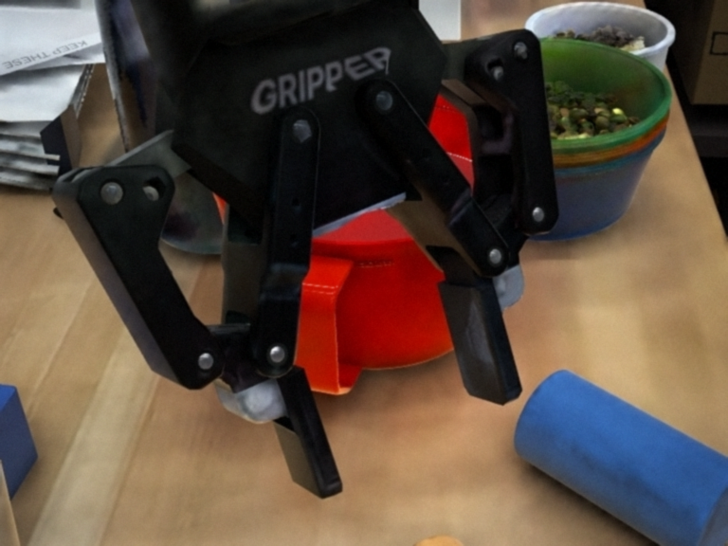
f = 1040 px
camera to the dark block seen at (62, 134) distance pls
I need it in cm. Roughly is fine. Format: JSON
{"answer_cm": 58}
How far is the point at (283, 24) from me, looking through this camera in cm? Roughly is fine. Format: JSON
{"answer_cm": 24}
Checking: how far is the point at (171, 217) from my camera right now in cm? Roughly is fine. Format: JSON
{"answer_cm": 51}
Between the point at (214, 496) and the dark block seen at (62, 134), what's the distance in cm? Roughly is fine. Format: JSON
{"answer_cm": 27}
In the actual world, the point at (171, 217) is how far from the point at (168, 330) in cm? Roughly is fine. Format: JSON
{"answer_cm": 27}
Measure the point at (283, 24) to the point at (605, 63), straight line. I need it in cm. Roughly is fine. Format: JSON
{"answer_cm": 36}
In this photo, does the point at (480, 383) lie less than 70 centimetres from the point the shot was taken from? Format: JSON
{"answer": true}
